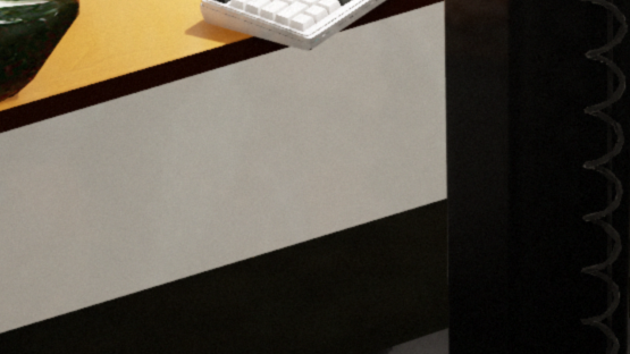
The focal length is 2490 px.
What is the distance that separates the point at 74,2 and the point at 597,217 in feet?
2.071

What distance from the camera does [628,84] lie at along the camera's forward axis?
234.7 centimetres

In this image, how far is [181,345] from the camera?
3513 mm

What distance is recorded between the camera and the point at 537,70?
2286mm

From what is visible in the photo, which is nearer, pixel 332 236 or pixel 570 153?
pixel 570 153

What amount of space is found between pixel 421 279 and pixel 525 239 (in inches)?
50.31

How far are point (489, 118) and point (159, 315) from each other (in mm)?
1323

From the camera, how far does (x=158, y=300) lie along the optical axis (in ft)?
11.879

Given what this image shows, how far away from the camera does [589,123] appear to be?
2.344m

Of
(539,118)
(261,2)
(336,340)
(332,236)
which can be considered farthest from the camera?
(332,236)

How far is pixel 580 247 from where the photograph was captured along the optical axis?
7.898 feet

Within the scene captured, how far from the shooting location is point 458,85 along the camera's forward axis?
7.824 ft

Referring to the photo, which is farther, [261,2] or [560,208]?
[261,2]

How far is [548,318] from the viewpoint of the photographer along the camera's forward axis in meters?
2.427

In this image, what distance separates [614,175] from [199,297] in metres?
1.371

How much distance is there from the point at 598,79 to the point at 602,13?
2.71 inches

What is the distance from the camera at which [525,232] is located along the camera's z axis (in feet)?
7.759

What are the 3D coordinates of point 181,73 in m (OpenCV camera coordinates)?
(-0.142, -0.110, 2.634)

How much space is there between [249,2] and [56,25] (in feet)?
0.693

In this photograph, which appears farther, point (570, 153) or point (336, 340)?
point (336, 340)

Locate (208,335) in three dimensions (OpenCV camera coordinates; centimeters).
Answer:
(-15.1, 22.4, 353.4)

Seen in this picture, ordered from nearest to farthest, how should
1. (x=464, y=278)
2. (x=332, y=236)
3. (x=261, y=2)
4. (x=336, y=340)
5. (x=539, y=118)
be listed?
(x=539, y=118) → (x=464, y=278) → (x=261, y=2) → (x=336, y=340) → (x=332, y=236)

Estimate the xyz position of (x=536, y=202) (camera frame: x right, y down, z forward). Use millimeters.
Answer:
(210, 24, 2354)
